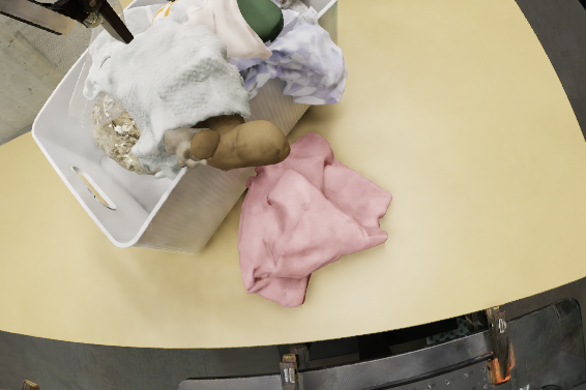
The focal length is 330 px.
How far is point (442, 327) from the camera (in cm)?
101.0
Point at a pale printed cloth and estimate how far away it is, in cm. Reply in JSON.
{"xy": [228, 25], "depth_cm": 28.1}
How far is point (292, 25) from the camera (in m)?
0.329
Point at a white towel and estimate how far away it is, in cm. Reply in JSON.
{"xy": [164, 60], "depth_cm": 27.1}
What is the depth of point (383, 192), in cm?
42.7
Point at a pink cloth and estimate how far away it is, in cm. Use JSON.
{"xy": [283, 231], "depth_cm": 35.5}
